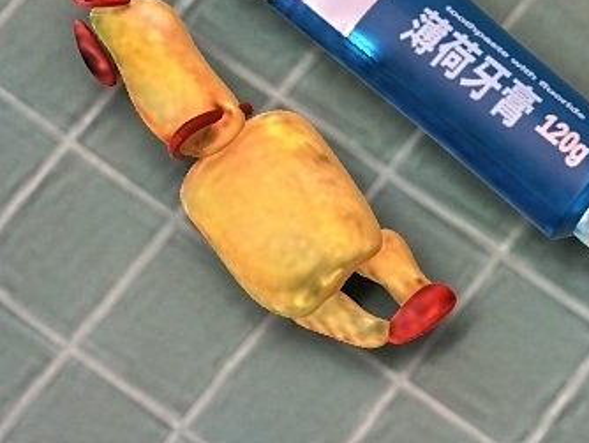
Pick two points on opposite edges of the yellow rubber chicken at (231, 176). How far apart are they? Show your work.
Real size ≈ 4.2 cm
Endpoints: (187, 215), (301, 118)
Size in pixels = sqrt((301 - 187)^2 + (215 - 118)^2) = 150 px
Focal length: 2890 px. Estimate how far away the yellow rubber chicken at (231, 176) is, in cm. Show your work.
Distance = focal length * real size / size in pixels = 2890 * 4.2 / 150 = 80.9 cm
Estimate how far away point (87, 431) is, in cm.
80.2
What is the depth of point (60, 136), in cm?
83.1
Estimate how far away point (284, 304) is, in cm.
79.8
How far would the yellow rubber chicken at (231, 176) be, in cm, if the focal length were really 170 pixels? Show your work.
Distance = focal length * real size / size in pixels = 170 * 4.2 / 150 = 4.8 cm
